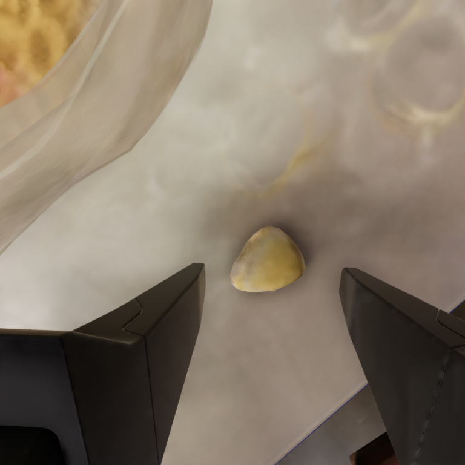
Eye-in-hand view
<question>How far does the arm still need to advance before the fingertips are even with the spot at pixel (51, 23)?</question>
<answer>0.018 m.</answer>
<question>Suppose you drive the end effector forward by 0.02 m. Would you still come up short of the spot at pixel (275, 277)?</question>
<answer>No.</answer>
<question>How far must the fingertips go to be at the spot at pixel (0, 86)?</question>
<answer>0.113 m.</answer>
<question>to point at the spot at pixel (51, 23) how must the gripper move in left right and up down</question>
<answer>Left: 0.072 m; up: 0.080 m.</answer>
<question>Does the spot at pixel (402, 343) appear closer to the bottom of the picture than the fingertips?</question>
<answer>Yes.</answer>
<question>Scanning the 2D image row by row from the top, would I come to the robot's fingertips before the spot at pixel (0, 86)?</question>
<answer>No.</answer>
